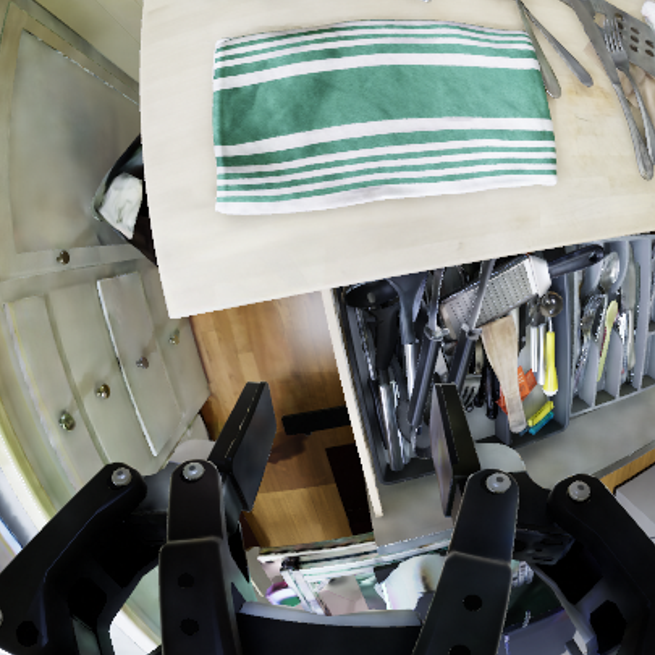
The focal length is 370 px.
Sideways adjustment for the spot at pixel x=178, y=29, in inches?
7.4 to the left
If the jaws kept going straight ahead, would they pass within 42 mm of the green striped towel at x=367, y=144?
no
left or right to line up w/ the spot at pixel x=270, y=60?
left
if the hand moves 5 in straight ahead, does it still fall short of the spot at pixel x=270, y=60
yes
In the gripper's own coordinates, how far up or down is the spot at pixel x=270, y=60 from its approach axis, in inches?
6.8 up
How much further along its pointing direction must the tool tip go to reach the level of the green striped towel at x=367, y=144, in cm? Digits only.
22.5
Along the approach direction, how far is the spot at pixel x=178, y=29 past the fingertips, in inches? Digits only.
9.3
